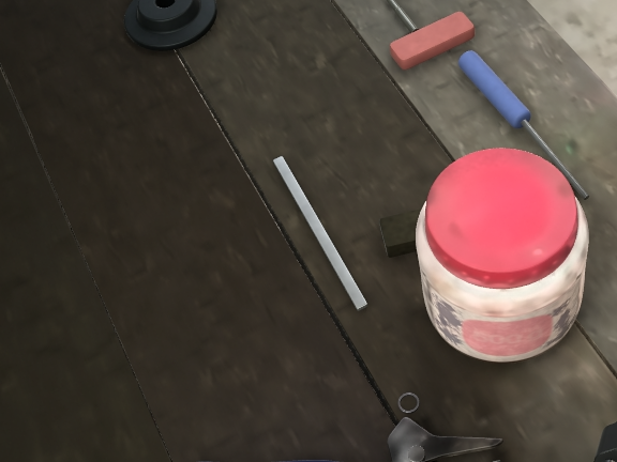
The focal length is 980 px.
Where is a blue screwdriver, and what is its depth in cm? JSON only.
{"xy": [482, 73], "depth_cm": 83.3}
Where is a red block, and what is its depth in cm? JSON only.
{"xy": [424, 49], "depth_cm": 86.0}
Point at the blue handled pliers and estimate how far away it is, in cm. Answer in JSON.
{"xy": [416, 445], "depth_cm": 66.0}
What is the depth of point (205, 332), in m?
0.738
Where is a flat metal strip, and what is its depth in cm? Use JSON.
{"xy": [343, 275], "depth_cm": 75.0}
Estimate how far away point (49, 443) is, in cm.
69.9
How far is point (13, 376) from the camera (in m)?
0.731
